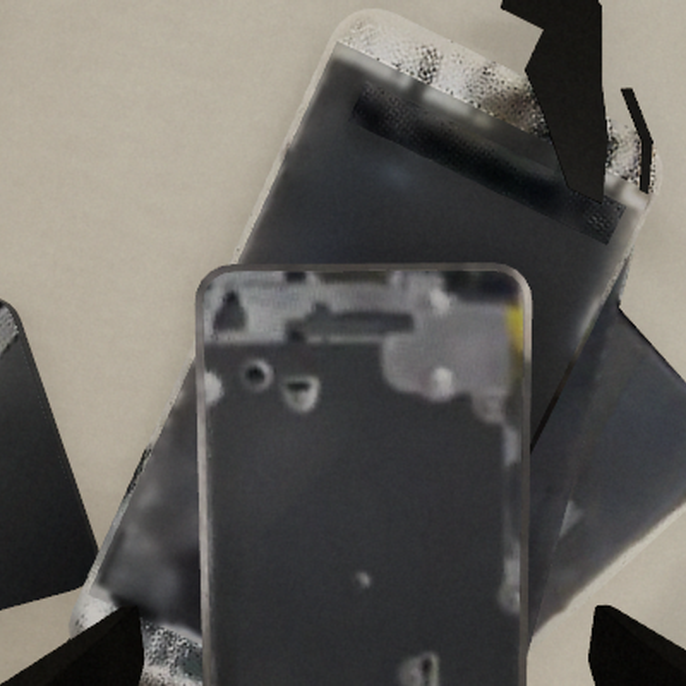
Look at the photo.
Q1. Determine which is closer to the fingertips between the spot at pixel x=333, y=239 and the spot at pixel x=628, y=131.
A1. the spot at pixel x=333, y=239

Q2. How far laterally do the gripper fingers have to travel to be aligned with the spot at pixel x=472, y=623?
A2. right 2.3 cm

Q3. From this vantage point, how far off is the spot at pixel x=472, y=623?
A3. 12.5 cm

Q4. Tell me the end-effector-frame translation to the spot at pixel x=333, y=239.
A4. left 0.7 cm / up 7.4 cm / forward 3.0 cm

